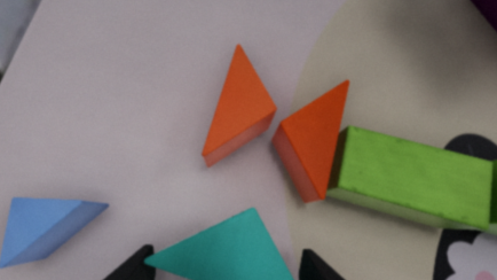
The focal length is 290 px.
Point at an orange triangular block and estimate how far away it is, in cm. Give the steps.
Position in the image: (307, 158)
Endpoints: (275, 130), (336, 143)
Apparent size = √((336 − 275)² + (143 − 130)²) = 62 px
True size ≈ 2.6 cm
Depth = focal length × true size / apparent size = 290 × 2.6 / 62 = 12.2 cm
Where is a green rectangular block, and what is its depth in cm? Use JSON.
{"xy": [462, 188], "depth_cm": 11.5}
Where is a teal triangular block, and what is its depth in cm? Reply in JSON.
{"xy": [234, 257], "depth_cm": 9.0}
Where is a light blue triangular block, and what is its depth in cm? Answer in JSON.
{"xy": [58, 219], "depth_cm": 11.3}
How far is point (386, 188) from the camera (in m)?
0.12
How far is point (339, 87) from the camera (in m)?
0.12
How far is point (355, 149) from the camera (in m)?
0.12
